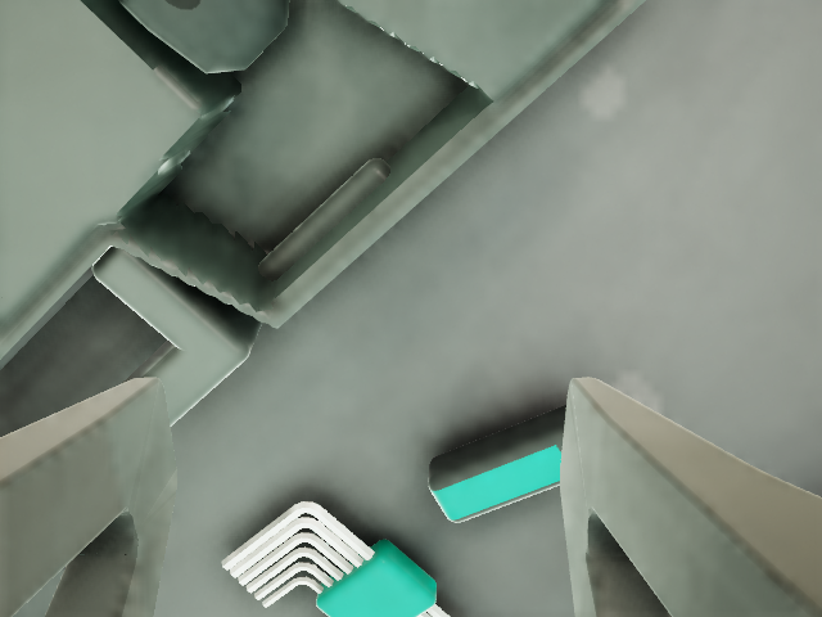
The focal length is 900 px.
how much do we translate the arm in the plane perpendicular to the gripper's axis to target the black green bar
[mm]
right by 14; down by 70
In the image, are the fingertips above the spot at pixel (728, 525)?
yes
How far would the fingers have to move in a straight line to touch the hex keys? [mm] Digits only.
127
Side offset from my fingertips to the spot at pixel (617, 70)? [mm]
right by 43
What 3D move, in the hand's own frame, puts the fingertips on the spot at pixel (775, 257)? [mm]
right by 79; down by 22; forward by 88
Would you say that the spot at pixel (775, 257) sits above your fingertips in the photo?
yes
